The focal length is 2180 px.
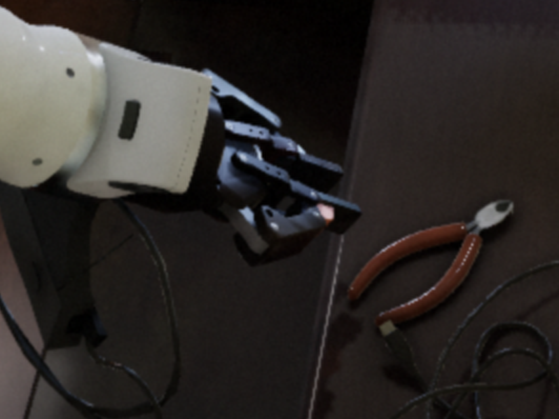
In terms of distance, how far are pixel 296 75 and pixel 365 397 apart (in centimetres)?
55.1

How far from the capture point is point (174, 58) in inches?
71.18

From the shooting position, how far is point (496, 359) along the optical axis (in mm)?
1258

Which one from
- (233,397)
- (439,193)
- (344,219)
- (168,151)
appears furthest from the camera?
(233,397)

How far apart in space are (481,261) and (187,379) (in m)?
0.34

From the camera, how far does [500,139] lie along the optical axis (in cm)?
140.6

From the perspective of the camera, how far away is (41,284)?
1198 mm

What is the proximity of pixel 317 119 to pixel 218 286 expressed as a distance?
18.3cm

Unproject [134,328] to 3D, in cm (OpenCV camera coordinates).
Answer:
(-10.8, 8.9, 163.8)

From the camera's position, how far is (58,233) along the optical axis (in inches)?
47.29

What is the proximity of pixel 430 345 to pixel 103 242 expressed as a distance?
0.45 m

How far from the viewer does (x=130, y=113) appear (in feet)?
3.70

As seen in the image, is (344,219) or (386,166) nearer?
(344,219)

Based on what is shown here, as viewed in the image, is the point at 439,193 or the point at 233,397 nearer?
the point at 439,193

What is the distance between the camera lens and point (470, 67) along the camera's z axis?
56.95 inches

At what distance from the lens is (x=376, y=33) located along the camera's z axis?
1.47 meters

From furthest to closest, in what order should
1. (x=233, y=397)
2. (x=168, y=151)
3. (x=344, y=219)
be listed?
(x=233, y=397)
(x=344, y=219)
(x=168, y=151)

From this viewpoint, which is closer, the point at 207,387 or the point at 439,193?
the point at 439,193

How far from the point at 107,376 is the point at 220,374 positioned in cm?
8.3

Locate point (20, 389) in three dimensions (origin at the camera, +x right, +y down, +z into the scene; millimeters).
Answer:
(-190, 132, 1609)

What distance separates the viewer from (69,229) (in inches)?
47.14

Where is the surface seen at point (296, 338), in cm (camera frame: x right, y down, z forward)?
(1.3, 9.6, 162.6)

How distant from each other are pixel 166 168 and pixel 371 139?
319 millimetres
